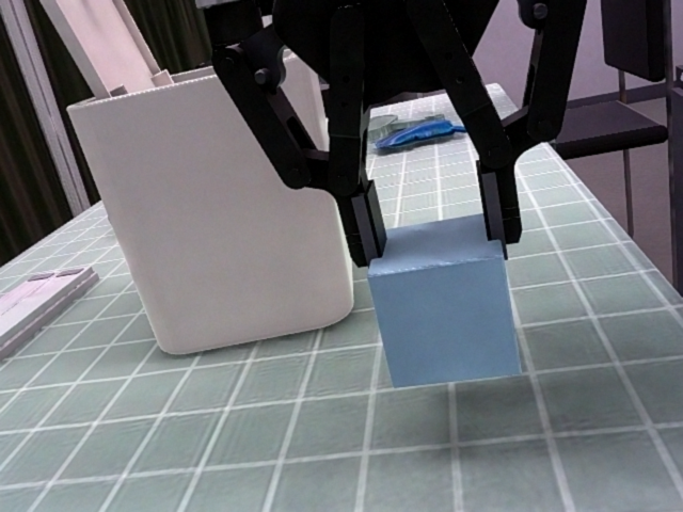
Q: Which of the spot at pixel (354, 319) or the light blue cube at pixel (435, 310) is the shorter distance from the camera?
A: The light blue cube at pixel (435, 310)
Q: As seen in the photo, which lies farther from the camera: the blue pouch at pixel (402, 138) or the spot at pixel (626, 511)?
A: The blue pouch at pixel (402, 138)
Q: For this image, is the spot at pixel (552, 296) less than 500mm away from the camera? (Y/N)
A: Y
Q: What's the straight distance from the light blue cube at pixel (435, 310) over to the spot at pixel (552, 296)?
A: 163mm
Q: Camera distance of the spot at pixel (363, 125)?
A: 247mm
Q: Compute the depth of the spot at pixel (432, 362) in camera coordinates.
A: 259mm
